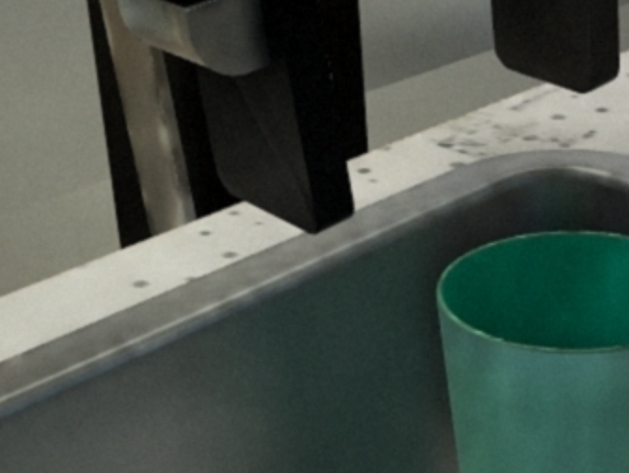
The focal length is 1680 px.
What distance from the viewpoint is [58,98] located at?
210.9 cm

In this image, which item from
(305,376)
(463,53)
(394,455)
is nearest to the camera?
(305,376)

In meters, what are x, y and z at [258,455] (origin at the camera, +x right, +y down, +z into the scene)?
(-0.010, 0.039, 0.301)

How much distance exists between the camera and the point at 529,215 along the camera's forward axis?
33.6 centimetres

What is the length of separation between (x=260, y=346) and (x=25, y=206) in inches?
60.30

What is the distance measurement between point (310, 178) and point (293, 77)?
1.5 centimetres

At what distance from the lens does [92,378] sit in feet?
0.895

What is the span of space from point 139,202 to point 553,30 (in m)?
0.341

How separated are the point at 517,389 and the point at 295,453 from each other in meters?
0.049

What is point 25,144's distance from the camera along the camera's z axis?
1.966 metres

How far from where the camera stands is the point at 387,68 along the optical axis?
2136mm

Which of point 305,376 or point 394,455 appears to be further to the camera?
point 394,455

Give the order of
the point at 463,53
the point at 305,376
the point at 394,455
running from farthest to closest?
the point at 463,53, the point at 394,455, the point at 305,376

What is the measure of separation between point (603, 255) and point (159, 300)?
0.275ft

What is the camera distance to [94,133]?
1.986 meters

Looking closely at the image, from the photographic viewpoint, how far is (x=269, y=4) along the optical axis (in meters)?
0.215

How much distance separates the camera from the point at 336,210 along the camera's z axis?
23.0cm

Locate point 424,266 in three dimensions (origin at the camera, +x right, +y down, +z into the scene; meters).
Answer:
(0.021, 0.006, 0.320)

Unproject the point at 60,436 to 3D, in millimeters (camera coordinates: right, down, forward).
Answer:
(-41, 32, 271)

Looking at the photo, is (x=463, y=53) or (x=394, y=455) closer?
(x=394, y=455)

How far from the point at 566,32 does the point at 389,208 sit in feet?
0.247

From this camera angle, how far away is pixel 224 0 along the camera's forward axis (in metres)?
0.213
